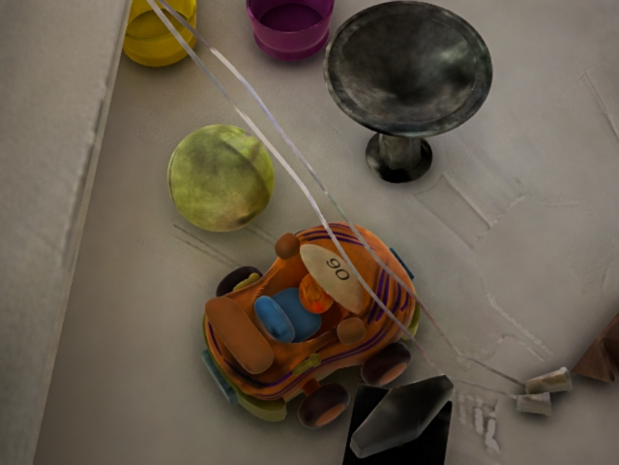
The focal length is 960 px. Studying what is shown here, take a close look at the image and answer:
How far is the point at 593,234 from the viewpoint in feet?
1.934

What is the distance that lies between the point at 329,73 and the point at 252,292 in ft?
0.427

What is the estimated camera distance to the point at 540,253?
0.584m

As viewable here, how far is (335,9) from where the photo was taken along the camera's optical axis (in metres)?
0.680

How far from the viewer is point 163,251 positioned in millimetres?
587

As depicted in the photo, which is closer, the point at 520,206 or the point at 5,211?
the point at 5,211

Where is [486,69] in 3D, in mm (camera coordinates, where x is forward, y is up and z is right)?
(541, 91, 99)

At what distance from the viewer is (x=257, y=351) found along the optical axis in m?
0.488

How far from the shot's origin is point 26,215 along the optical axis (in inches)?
20.27

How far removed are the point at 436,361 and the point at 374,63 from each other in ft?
0.574

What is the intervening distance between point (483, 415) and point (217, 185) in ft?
0.643

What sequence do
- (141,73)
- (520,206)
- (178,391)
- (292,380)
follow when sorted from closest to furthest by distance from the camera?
(292,380)
(178,391)
(520,206)
(141,73)

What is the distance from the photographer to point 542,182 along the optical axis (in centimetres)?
60.8

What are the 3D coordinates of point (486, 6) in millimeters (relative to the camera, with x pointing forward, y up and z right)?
(679, 159, 124)

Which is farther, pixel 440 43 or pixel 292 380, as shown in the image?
pixel 440 43

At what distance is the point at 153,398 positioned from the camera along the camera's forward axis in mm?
542

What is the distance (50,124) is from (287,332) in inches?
7.18
